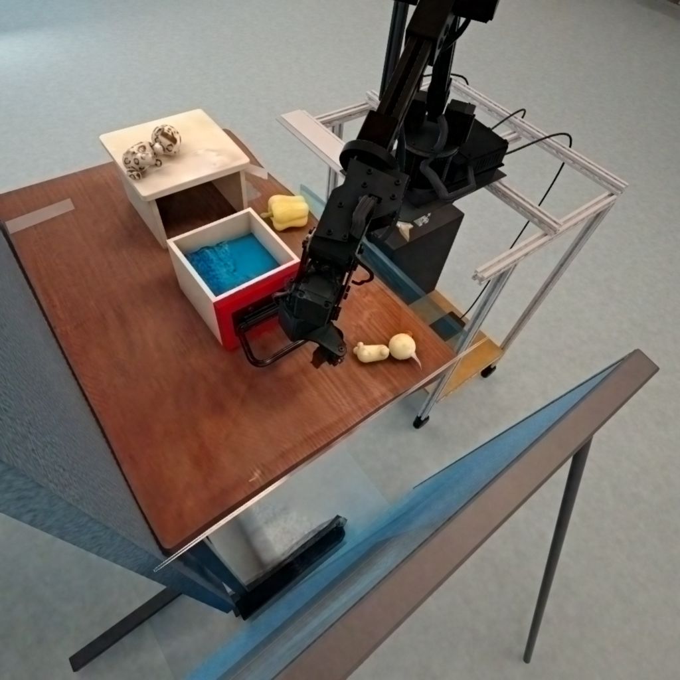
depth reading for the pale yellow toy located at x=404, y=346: 21 inches
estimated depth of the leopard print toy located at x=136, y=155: 21 inches
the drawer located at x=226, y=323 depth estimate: 19 inches
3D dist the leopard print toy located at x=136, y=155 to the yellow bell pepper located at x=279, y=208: 8 inches
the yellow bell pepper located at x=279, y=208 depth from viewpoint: 25 inches
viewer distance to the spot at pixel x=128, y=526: 13 inches
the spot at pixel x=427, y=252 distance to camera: 45 inches
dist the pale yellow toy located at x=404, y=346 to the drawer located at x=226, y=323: 8 inches
